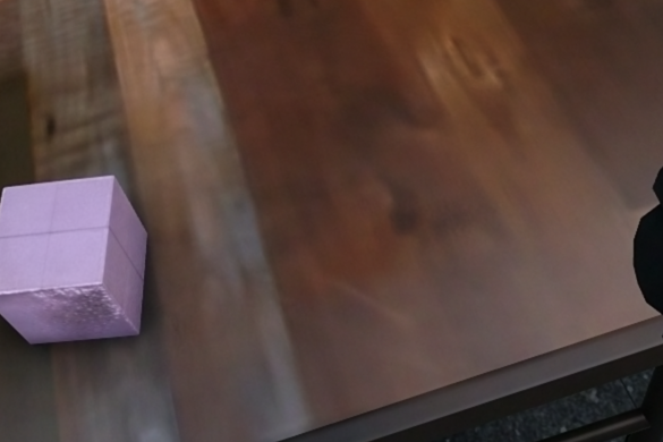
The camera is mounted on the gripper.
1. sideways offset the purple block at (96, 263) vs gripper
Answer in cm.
About 6.5cm to the left, I think.
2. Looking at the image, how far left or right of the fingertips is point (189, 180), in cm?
Something like 3.5cm to the left.
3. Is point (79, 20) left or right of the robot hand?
I'd say left.
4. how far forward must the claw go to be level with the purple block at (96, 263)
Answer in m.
Estimated 0.155m.
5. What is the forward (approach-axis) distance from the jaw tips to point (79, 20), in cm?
35.0cm.
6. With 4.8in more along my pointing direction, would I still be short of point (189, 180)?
yes
